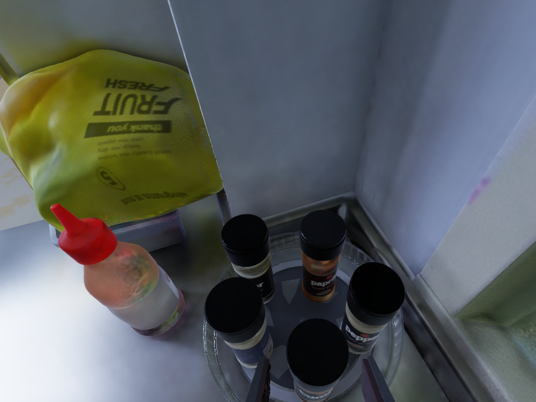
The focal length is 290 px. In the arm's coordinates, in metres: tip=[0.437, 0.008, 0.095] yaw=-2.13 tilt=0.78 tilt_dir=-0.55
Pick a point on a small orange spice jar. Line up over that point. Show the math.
Small orange spice jar: pixel (318, 224)
Going straight down, the gripper lands at: (315, 379)
Gap right in the image ≈ 0.006 m
Gap up in the image ≈ 0.115 m
Image right, in the arm's axes = (cos(yaw), sin(yaw)) = (cos(-2.13), sin(-2.13)) = (-0.531, -0.848)
Image up, in the arm's axes = (-sin(yaw), cos(yaw)) = (0.848, -0.531)
Move = gap right × image right + gap up × image up = 0.006 × (-0.531, -0.848) + 0.115 × (0.848, -0.531) = (0.094, -0.066) m
New position = tip + move = (0.437, 0.008) + (0.094, -0.066) = (0.531, -0.058) m
Distance to move = √(0.094² + (-0.066)²) = 0.115 m
Lined up before the move (within 0.02 m)? 0.115 ≥ 0.02, so no
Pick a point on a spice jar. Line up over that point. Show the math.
Spice jar: pixel (236, 229)
Going straight down, the gripper lands at: (315, 379)
Gap right in the image ≈ -0.066 m
Gap up in the image ≈ 0.112 m
Image right, in the arm's axes = (cos(yaw), sin(yaw)) = (cos(-2.13), sin(-2.13)) = (-0.531, -0.848)
Image up, in the arm's axes = (-sin(yaw), cos(yaw)) = (0.848, -0.531)
Move = gap right × image right + gap up × image up = -0.066 × (-0.531, -0.848) + 0.112 × (0.848, -0.531) = (0.130, -0.004) m
New position = tip + move = (0.437, 0.008) + (0.130, -0.004) = (0.567, 0.004) m
Distance to move = √(0.130² + (-0.004)²) = 0.130 m
Lined up before the move (within 0.02 m)? 0.130 ≥ 0.02, so no
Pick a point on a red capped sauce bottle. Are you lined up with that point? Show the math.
Red capped sauce bottle: pixel (121, 274)
Going straight down, the gripper lands at: (315, 379)
Gap right in the image ≈ -0.157 m
Gap up in the image ≈ 0.077 m
Image right, in the arm's axes = (cos(yaw), sin(yaw)) = (cos(-2.13), sin(-2.13)) = (-0.531, -0.848)
Image up, in the arm's axes = (-sin(yaw), cos(yaw)) = (0.848, -0.531)
Move = gap right × image right + gap up × image up = -0.157 × (-0.531, -0.848) + 0.077 × (0.848, -0.531) = (0.149, 0.092) m
New position = tip + move = (0.437, 0.008) + (0.149, 0.092) = (0.586, 0.100) m
Distance to move = √(0.149² + 0.092²) = 0.175 m
Lined up (within 0.02 m)? 0.175 ≥ 0.02, so no
